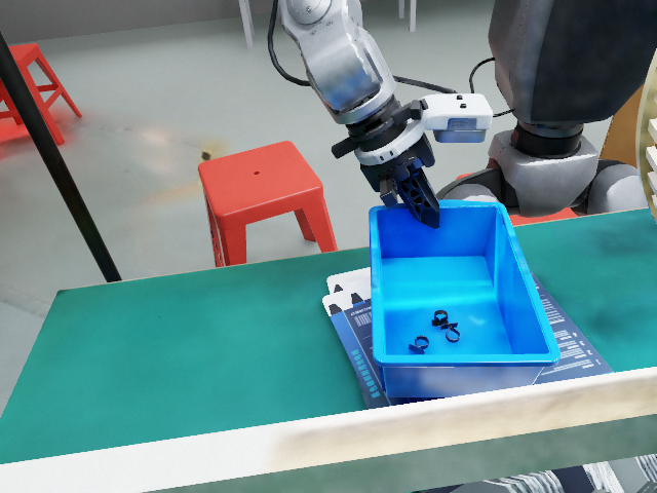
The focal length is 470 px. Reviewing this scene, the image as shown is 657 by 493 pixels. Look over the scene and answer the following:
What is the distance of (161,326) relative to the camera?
0.51 meters

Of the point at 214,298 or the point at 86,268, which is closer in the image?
the point at 214,298

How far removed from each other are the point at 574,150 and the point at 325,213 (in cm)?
69.8

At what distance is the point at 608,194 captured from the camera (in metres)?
0.68

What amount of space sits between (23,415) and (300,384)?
0.865ft

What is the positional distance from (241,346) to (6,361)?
1.29 meters

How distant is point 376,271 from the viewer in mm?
402

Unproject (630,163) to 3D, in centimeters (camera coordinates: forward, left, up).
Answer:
(126.4, -81.7, 22.3)

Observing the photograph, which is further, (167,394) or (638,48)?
(638,48)

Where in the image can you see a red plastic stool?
[226,188]

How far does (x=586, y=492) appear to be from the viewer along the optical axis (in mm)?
275

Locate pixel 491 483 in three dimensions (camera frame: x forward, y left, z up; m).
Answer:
(0.288, -0.100, -0.146)

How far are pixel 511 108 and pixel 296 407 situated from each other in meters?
0.46

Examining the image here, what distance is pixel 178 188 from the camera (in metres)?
2.06

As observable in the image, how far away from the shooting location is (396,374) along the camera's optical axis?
1.171ft

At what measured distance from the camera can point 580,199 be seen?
708 mm

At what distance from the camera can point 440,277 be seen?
0.48 metres

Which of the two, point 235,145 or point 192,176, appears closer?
point 192,176
